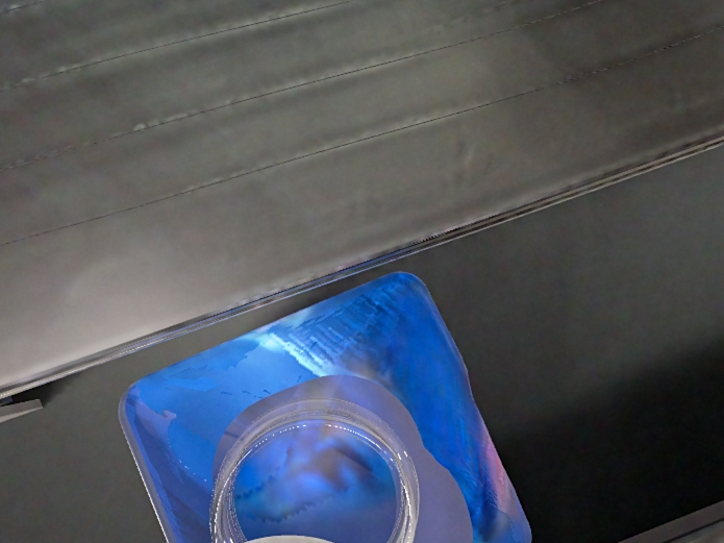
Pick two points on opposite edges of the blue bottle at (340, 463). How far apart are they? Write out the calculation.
Physical size ≈ 7.1 cm
Endpoints: (165, 536), (476, 407)
Size in pixels = √((476 - 165)² + (536 - 407)²) = 337 px
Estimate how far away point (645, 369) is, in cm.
33.1
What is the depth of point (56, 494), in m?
0.32
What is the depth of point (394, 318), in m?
0.18
